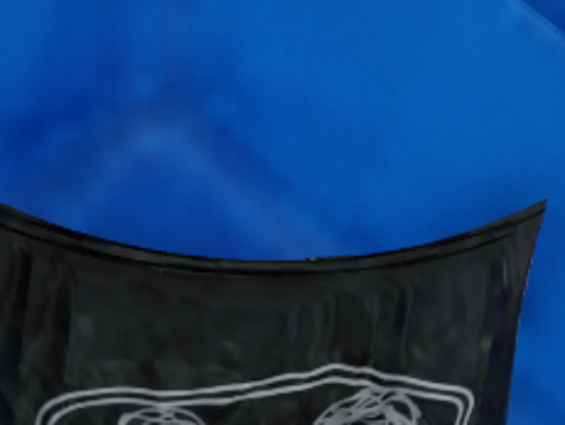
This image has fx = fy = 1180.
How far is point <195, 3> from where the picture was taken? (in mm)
233
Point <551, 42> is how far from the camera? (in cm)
18.4
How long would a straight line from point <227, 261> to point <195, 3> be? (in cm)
8.0
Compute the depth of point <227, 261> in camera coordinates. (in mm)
170
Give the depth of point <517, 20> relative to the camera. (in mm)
186
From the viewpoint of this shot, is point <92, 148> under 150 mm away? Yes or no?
no
